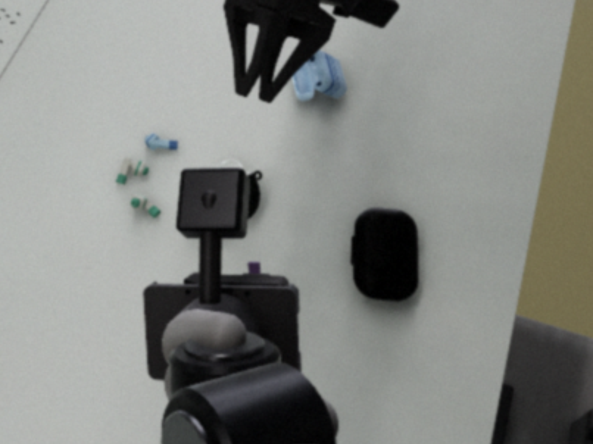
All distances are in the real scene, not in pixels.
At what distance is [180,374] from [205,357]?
0.01 m

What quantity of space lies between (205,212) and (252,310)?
0.237 ft

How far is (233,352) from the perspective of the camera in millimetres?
395

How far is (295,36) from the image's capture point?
2.200 ft

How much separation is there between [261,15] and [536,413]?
873 mm

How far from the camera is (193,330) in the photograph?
0.42 meters

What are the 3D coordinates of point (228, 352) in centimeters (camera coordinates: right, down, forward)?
(-3.4, 6.5, 39.5)

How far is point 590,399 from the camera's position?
1.27 metres

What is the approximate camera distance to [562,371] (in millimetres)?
1291

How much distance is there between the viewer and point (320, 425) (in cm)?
34.5

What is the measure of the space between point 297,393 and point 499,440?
0.96 metres

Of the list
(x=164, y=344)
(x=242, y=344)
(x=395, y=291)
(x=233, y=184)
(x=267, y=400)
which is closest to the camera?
(x=267, y=400)

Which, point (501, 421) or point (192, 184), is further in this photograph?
point (501, 421)

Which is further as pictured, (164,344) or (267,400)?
(164,344)

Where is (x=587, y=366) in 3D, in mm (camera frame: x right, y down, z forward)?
(459, 229, 1297)

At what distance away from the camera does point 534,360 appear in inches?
51.02

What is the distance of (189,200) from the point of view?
491 millimetres
